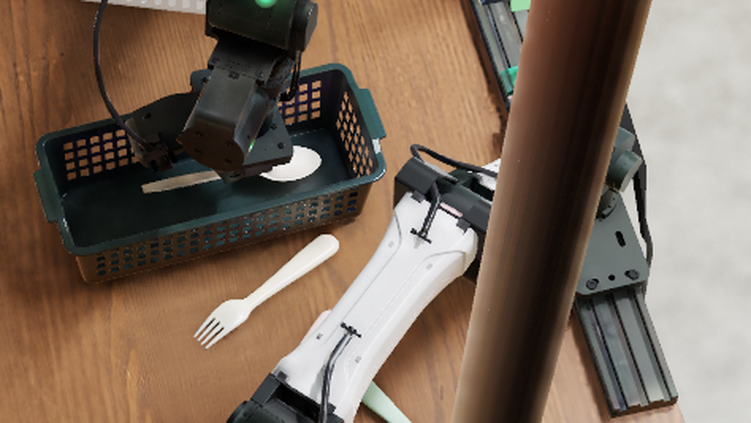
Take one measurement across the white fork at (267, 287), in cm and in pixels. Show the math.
Physical size ≈ 15.7 cm
Edge pixels: (198, 338), (335, 238)
Apparent size = √((335 - 198)² + (338 - 238)²) = 170 px
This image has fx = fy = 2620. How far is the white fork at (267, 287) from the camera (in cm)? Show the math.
Depth = focal length × physical size / apparent size = 2620 × 15.7 / 170 = 242.0 cm
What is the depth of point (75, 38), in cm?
245.2
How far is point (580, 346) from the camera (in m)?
2.311
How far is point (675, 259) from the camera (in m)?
3.195
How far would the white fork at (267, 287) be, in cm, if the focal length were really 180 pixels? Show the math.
Depth = focal length × physical size / apparent size = 180 × 15.7 / 170 = 16.6 cm
